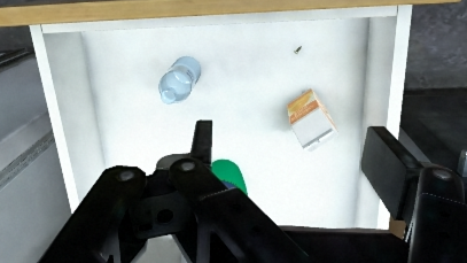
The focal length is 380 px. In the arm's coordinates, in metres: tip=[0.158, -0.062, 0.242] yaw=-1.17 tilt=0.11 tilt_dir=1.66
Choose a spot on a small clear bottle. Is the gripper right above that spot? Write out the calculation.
Small clear bottle: at (180, 70)
Spot straight below the gripper: (268, 28)
Error right in the picture ≈ -0.097 m
Error up in the picture ≈ -0.042 m
Picture right, in the arm's axes = (cos(yaw), sin(yaw)) = (cos(-1.17), sin(-1.17)) = (0.390, -0.921)
Picture up, in the arm's axes = (-sin(yaw), cos(yaw)) = (0.921, 0.390)
Move = error right × picture right + error up × picture up = -0.097 × (0.390, -0.921) + (-0.042) × (0.921, 0.390) = (-0.077, 0.073) m
Target = tip + move = (0.158, -0.062) + (-0.077, 0.073) = (0.081, 0.011) m
Length of the move = √((-0.077)² + 0.073²) = 0.106 m
Lined up (within 0.02 m)? 0.106 ≥ 0.02, so no
